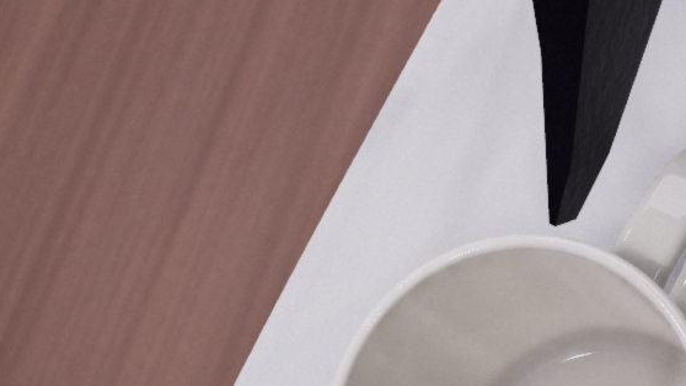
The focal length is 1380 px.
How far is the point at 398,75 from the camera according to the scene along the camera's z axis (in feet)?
1.343

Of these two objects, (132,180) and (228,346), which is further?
(132,180)

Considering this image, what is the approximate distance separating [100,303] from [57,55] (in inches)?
3.73

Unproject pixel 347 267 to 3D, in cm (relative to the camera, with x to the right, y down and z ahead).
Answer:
(0.1, 2.1, 39.2)

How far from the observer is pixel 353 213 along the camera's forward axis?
396mm

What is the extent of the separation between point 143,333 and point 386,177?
0.090 metres

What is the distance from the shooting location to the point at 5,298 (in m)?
0.452

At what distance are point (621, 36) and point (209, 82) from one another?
186 mm

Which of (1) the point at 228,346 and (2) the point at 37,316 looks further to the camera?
(2) the point at 37,316

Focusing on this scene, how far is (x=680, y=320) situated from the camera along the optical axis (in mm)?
255

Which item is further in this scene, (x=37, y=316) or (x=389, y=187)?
(x=37, y=316)

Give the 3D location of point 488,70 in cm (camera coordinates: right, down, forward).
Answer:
(4.2, -3.5, 39.2)

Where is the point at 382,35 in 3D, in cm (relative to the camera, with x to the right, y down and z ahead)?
(1.2, -4.8, 41.7)

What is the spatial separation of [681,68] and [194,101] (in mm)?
159

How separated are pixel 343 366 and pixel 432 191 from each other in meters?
0.114

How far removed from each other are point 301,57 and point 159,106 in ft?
0.172

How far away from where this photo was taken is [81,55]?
0.472m

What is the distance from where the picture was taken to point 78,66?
18.56 inches

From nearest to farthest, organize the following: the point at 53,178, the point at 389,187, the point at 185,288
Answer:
the point at 389,187, the point at 185,288, the point at 53,178

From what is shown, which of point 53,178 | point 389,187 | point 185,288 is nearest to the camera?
point 389,187

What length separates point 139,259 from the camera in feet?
1.416

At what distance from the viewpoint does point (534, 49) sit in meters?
0.386

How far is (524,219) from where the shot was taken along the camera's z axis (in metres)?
0.372
